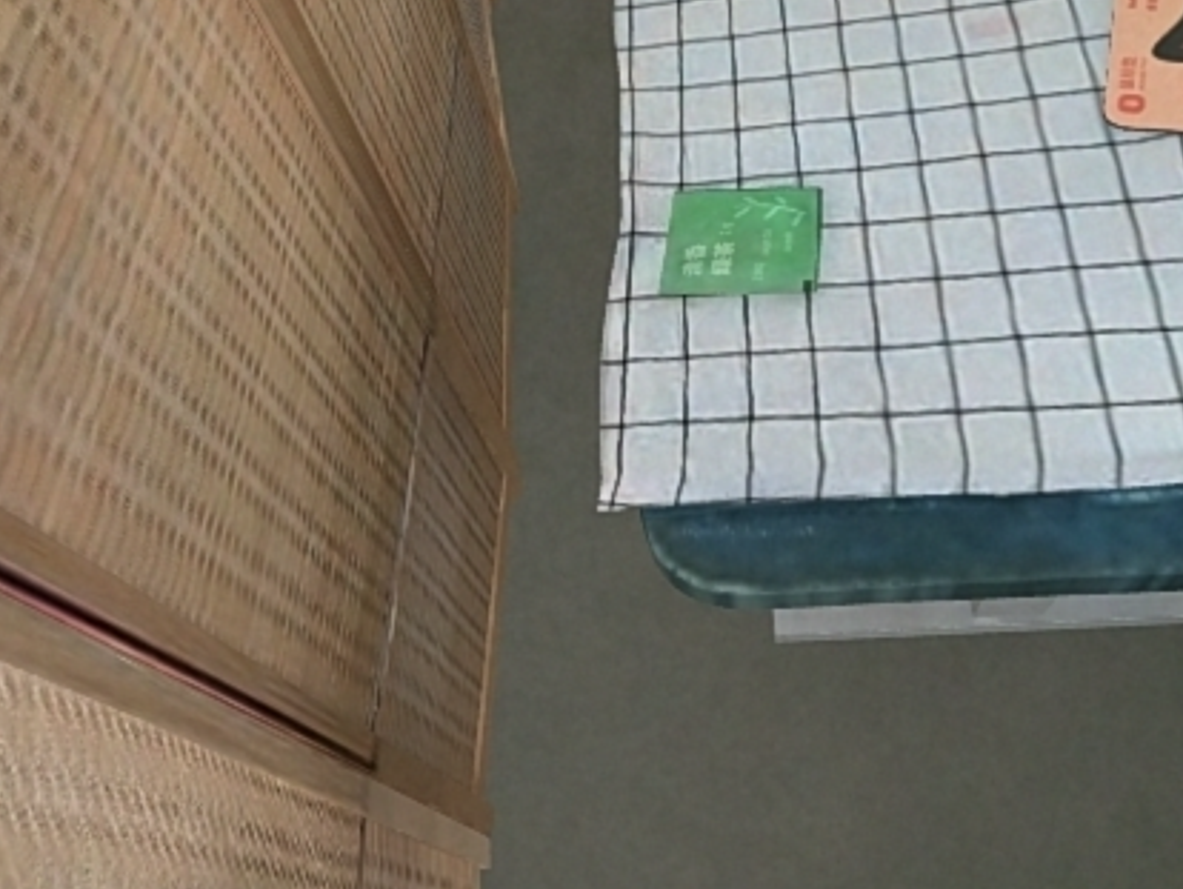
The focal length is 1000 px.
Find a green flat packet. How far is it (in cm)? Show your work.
Location: (775, 247)
Endpoints: (665, 240), (819, 240)
Apparent size = 819 - 665 = 154 px
Real size ~ 9.9 cm
Distance from the camera = focal length * real size / apparent size = 1000 * 9.9 / 154 = 64.3 cm
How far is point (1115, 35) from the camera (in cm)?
66.8
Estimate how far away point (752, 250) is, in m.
0.647
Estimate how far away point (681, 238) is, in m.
0.665
